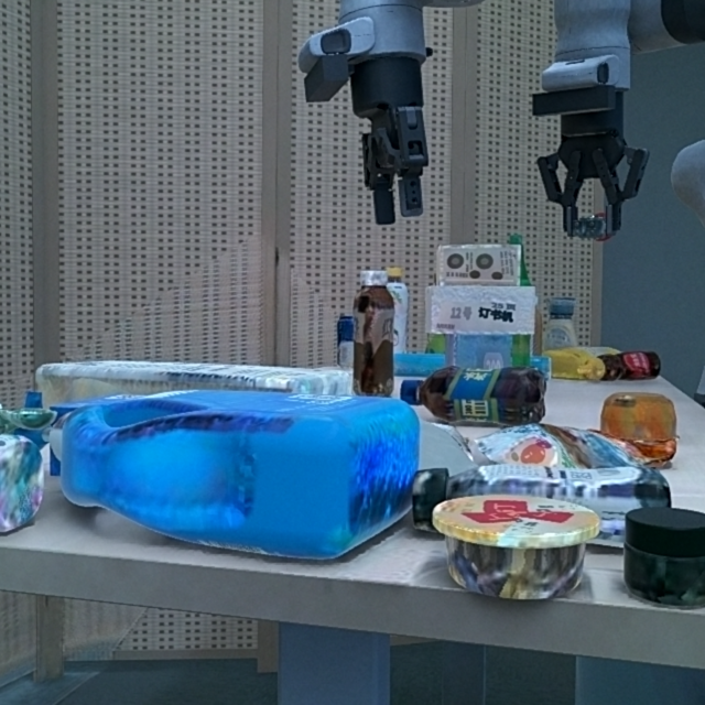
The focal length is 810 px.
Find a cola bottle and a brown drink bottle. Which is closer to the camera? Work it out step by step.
Cola bottle: at (488, 403), depth ≈ 86.8 cm
Brown drink bottle: at (378, 342), depth ≈ 116.5 cm
Depths: 86.8 < 116.5
Closer to the camera: cola bottle
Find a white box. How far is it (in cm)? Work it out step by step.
Location: (446, 302)
Edges: (425, 310), (535, 310)
Size in pixels = 535 - 425 = 110 px
Real size ≈ 13.5 cm
Distance = focal length * real size / size in pixels = 810 * 13.5 / 110 = 99.4 cm
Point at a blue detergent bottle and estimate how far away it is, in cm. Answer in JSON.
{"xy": [270, 467], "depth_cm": 40.0}
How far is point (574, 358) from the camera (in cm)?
149.9
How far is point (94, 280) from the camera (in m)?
1.895
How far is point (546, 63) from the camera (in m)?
2.129
